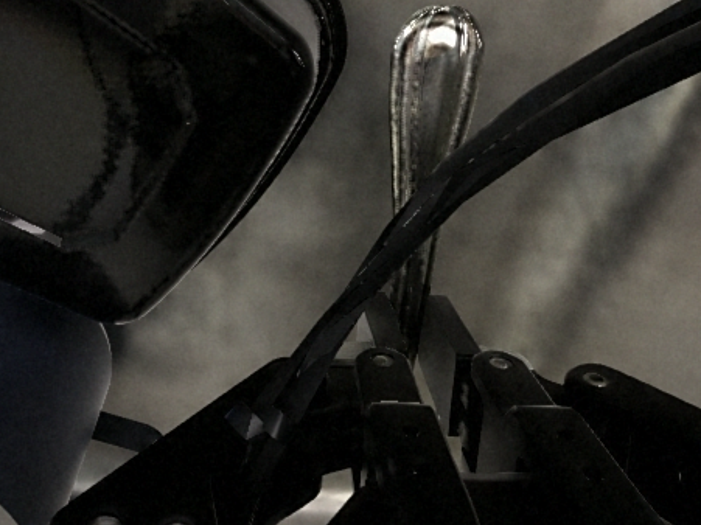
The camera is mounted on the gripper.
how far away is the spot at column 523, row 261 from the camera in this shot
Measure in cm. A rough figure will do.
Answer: Depth: 24 cm.
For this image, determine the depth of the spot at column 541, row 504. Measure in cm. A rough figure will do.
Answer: It's roughly 10 cm from the lens.
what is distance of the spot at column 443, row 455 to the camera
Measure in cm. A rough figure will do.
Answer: Approximately 9 cm.
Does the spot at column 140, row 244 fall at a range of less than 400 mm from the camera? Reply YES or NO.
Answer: YES
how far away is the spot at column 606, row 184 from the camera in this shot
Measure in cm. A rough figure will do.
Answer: About 21 cm from the camera.
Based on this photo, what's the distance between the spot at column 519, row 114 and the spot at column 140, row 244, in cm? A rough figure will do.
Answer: About 11 cm.
